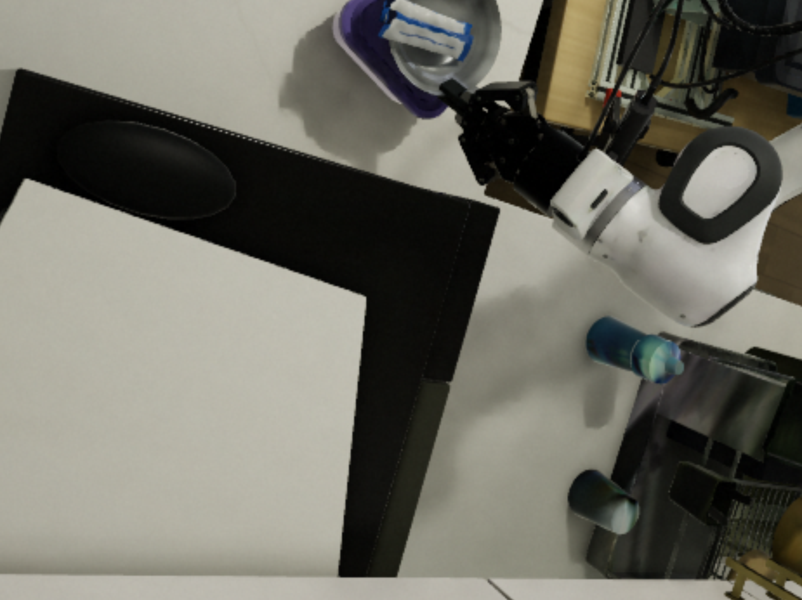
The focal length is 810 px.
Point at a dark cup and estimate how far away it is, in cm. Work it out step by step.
Location: (617, 505)
Endpoints: (571, 484), (638, 518)
Span in the image = √((638 − 571)² + (518 − 484)²) = 75 px
True span ≈ 10.6 cm
Distance = focal length × true span ÷ span in the image = 810 × 10.6 ÷ 75 = 114.5 cm
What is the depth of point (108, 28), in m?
0.775
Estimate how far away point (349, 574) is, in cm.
64.4
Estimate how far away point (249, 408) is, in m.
0.545
